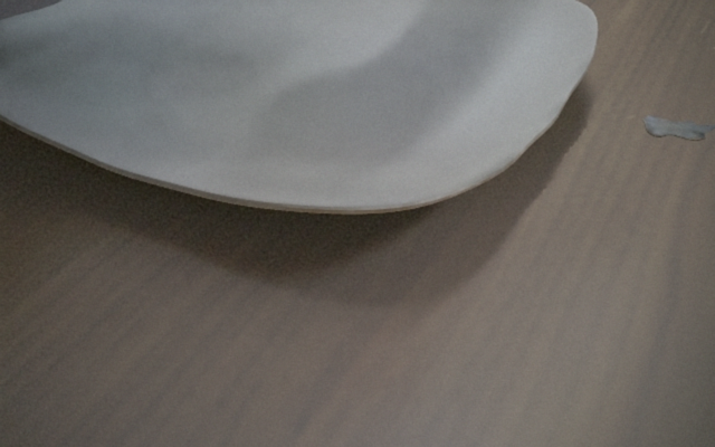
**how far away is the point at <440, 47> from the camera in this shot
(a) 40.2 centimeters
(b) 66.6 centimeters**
a

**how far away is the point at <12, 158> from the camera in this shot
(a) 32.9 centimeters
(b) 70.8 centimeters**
a

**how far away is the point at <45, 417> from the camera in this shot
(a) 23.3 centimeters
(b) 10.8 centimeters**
a

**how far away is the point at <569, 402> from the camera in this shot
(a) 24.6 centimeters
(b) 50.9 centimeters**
a

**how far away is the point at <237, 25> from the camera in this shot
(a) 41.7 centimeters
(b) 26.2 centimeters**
a

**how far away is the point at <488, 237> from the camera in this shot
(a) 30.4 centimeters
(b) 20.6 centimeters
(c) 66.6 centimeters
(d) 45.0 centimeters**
a

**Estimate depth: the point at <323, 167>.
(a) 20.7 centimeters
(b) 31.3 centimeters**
b

